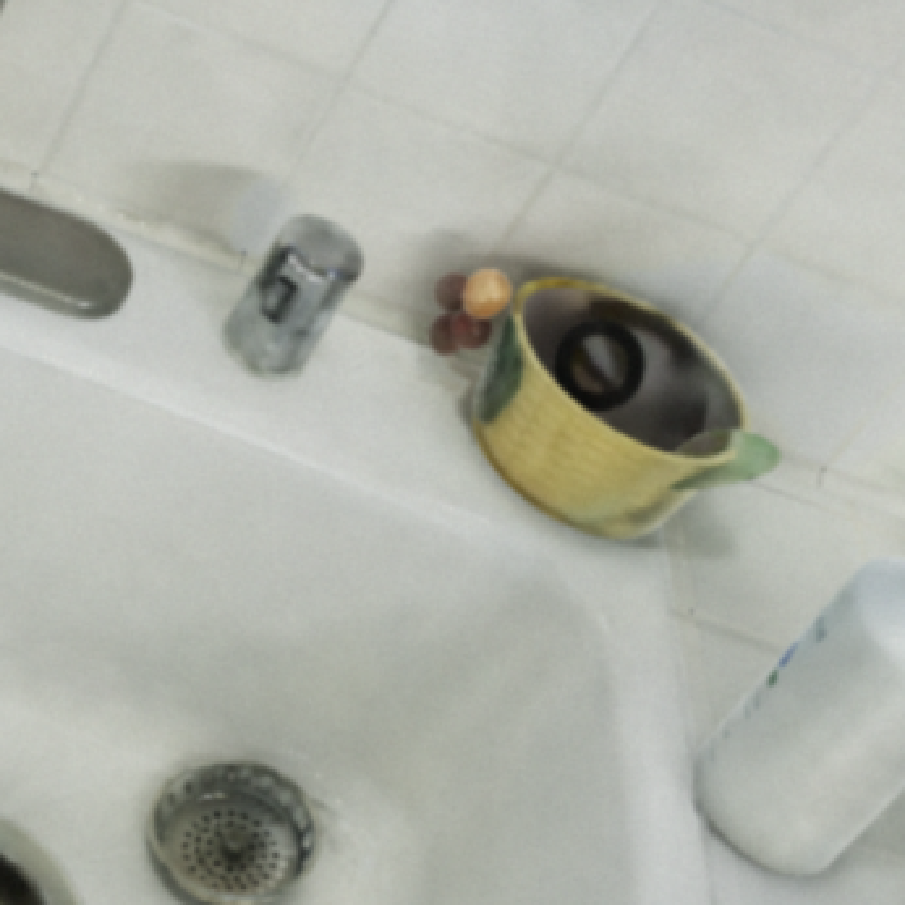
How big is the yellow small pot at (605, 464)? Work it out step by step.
Physical span ≈ 11.9 cm
Edge pixels: (507, 314), (690, 496)
Span in pixels = sqrt((690 - 507)^2 + (496 - 314)^2) = 258 px
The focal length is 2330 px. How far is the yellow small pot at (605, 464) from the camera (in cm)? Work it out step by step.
Distance from the camera = focal length * physical span / span in pixels = 2330 * 11.9 / 258 = 107.5 cm
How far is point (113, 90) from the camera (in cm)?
109.3
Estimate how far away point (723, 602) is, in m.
1.114
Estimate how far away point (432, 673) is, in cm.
114.7
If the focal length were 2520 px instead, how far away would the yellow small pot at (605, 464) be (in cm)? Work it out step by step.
Distance from the camera = focal length * physical span / span in pixels = 2520 * 11.9 / 258 = 116.2 cm
